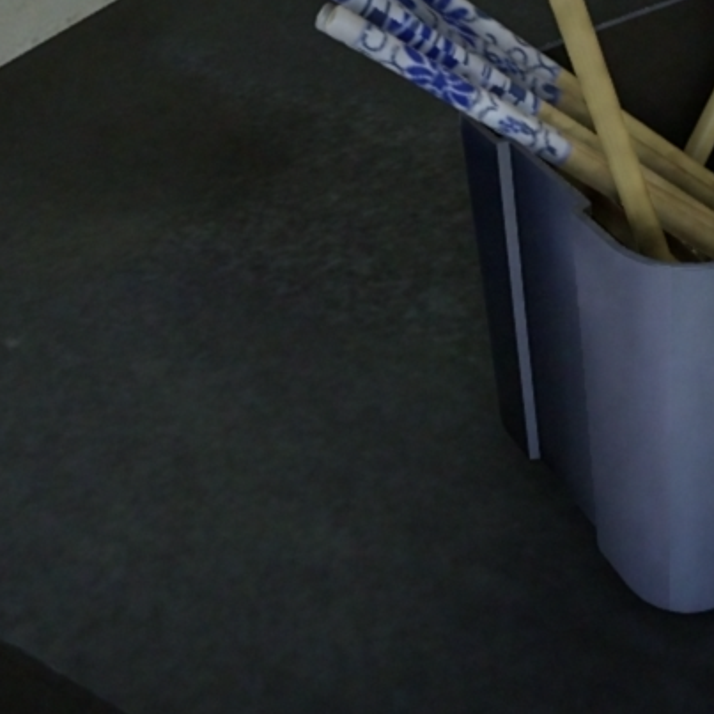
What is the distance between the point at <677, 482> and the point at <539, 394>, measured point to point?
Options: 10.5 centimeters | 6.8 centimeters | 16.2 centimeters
6.8 centimeters
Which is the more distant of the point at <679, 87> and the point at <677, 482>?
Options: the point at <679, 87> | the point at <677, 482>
the point at <679, 87>
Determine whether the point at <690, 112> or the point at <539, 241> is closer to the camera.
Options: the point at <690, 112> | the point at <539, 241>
the point at <539, 241>
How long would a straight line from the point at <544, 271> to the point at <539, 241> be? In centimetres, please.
0.9 centimeters
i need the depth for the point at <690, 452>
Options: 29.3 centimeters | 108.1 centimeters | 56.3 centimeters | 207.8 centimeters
29.3 centimeters
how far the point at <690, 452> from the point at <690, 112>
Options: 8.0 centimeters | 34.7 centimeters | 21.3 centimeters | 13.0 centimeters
13.0 centimeters
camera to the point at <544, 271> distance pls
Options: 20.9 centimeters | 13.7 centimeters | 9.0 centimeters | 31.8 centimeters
31.8 centimeters
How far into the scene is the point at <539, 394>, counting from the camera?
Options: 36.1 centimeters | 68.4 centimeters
36.1 centimeters
